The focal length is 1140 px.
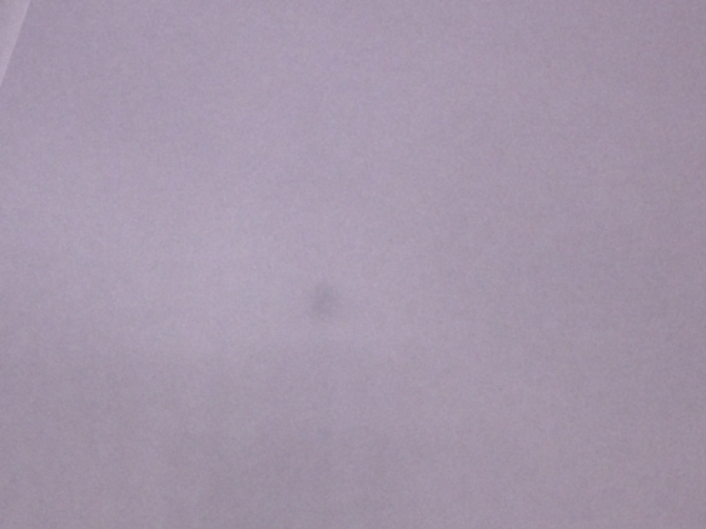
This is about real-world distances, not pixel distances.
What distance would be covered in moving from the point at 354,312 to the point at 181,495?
3.4cm

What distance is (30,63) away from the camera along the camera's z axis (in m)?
0.163

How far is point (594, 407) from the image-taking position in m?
0.156

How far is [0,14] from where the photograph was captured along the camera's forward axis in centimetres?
16.5

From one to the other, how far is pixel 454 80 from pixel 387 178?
0.017m

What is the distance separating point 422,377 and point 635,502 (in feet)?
0.108

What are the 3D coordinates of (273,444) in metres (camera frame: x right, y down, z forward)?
(-0.011, 0.024, 0.154)

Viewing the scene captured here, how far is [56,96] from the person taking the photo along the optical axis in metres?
0.163

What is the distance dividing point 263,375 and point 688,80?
73 millimetres

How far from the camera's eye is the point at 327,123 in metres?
0.163

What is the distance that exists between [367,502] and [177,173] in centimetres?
5.3

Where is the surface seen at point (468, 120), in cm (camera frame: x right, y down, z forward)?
(1.6, -2.0, 16.3)

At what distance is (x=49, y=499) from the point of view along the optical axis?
0.498 feet

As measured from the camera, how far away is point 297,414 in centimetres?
15.5

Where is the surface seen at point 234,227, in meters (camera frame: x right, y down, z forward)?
(-0.017, -0.005, 0.159)

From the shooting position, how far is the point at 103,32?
6.48 inches

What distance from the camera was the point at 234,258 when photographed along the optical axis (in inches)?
6.24

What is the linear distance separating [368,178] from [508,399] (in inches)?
1.43
